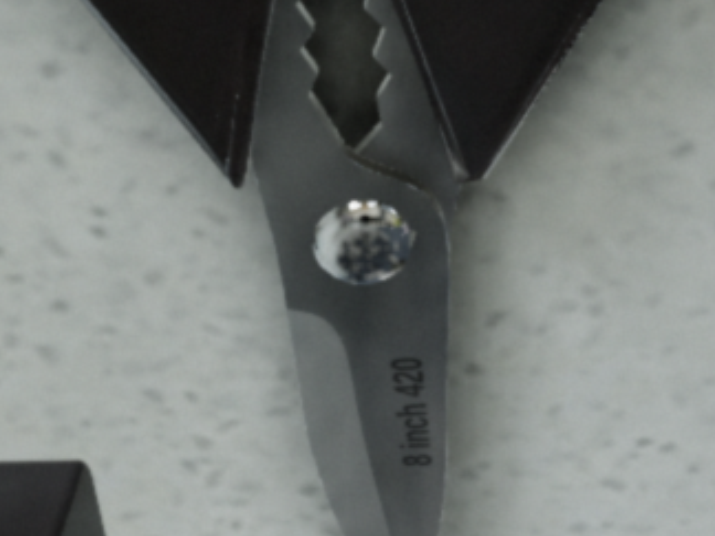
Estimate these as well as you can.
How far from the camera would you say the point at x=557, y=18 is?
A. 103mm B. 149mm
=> B. 149mm
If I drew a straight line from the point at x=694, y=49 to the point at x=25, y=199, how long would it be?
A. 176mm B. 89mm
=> B. 89mm
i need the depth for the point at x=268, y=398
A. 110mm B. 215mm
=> B. 215mm
